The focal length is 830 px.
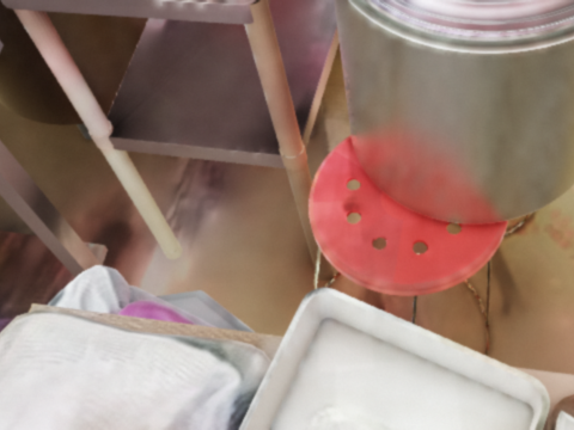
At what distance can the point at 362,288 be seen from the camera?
1.643 meters

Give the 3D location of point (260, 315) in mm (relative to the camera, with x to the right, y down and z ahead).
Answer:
(-54, 202, 1650)

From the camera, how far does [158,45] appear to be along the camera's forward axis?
4.761 ft

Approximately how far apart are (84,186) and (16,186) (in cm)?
60.3

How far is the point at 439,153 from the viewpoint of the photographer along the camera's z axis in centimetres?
105.7

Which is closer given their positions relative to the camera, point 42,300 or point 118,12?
point 118,12

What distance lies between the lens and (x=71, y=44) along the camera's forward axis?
1.573m

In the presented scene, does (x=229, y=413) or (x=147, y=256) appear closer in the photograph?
(x=229, y=413)

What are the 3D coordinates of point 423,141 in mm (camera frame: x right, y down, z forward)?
(174, -93, 1048)

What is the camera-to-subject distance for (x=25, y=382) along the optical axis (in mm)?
800

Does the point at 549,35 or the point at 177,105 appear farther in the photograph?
the point at 177,105

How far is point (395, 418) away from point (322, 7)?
33.65 inches

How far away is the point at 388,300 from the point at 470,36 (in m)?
0.845

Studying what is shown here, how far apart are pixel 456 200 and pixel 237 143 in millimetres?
370

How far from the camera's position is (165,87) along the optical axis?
140.1cm

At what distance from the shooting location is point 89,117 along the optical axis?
1317mm

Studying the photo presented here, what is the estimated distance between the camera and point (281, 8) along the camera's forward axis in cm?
144.7

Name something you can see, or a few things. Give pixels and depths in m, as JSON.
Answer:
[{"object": "large metal container", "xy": [437, 129], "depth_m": 1.012}, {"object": "red stool", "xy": [330, 192], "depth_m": 1.272}]
